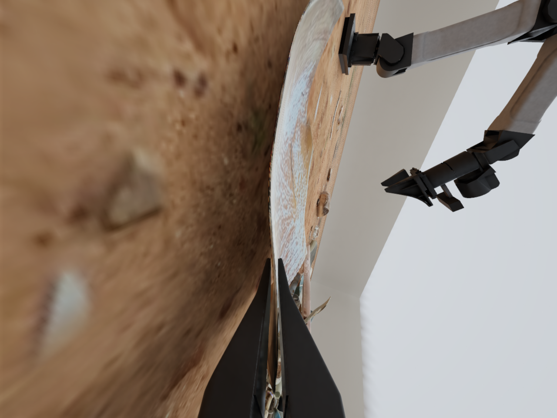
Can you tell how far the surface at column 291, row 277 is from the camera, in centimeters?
Roughly 21.1 cm from the viewpoint.
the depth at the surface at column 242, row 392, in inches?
Close to 2.7 in.
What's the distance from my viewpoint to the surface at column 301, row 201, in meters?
Looks like 0.263 m.
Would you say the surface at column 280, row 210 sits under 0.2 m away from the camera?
Yes
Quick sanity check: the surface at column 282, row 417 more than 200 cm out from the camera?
No
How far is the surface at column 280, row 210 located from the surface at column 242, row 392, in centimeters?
approx 11.9 cm
